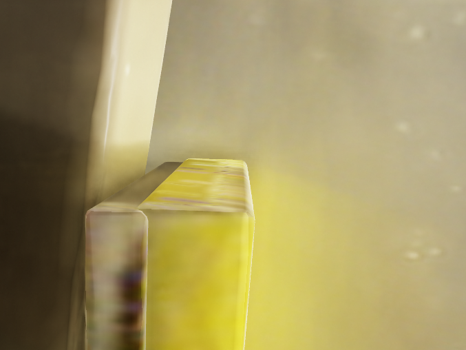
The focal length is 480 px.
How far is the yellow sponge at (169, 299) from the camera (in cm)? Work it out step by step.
Actual span ≈ 2.5 cm
Endpoints: (84, 299), (248, 299)
Span in the image = 248 - 84 = 164 px
Distance = focal length * actual span / span in the image = 480 * 2.5 / 164 = 7.3 cm
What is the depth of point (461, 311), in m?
0.143
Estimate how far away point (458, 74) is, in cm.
13.6
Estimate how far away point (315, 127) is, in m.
0.143
